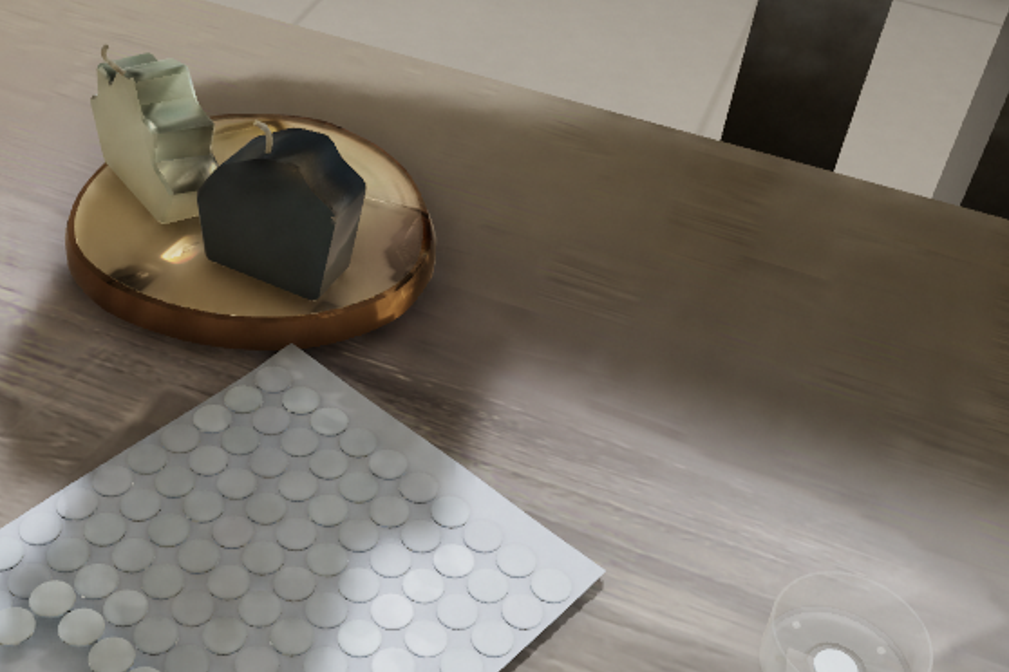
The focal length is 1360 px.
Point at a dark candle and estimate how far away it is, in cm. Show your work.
Pixel: (295, 244)
Endpoints: (209, 174), (355, 232)
Span in the image = sqrt((355 - 209)**2 + (232 - 174)**2) = 157 px
Actual span ~ 4.3 cm
Depth = focal length * actual span / span in the image = 1360 * 4.3 / 157 = 37.2 cm
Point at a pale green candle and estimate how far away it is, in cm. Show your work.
Pixel: (160, 159)
Endpoints: (137, 54), (178, 220)
Span in the image = sqrt((178 - 137)**2 + (220 - 54)**2) = 171 px
Actual span ~ 5.1 cm
Depth = focal length * actual span / span in the image = 1360 * 5.1 / 171 = 40.6 cm
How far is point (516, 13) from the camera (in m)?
2.041
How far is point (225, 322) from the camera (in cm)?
38.3
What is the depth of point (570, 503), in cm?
35.8
